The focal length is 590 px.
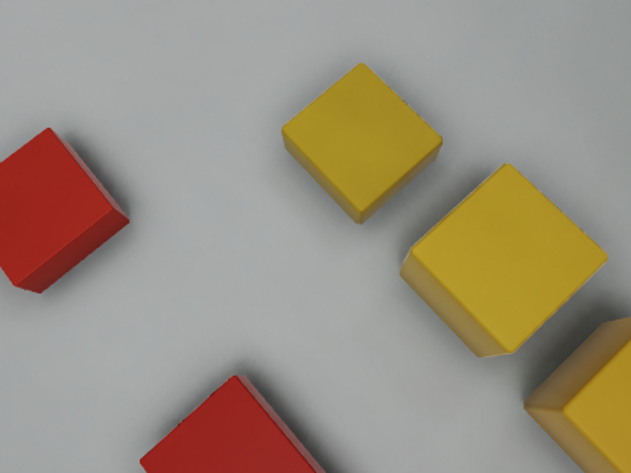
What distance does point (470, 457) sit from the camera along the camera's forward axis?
138mm

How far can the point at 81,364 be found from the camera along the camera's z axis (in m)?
0.146

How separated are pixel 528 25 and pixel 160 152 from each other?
108 millimetres

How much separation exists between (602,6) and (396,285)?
0.099m

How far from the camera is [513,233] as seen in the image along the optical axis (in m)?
0.122

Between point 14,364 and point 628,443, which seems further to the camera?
point 14,364

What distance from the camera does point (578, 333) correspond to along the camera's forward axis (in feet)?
0.471

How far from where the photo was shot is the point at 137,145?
0.160 meters

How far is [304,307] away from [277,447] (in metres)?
0.035

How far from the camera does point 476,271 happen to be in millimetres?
121

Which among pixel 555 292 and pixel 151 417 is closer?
pixel 555 292

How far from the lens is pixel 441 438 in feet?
0.456

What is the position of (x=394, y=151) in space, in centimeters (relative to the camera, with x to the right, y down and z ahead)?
(1.9, -2.1, 14.2)

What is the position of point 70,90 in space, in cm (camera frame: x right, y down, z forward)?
(-6.9, -4.1, 16.4)

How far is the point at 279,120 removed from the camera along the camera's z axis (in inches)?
6.29

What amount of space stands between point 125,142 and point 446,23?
95mm

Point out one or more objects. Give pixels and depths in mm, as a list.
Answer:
- yellow block (380, 133): 143 mm
- small red block (69, 216): 142 mm

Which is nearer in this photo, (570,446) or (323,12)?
(570,446)
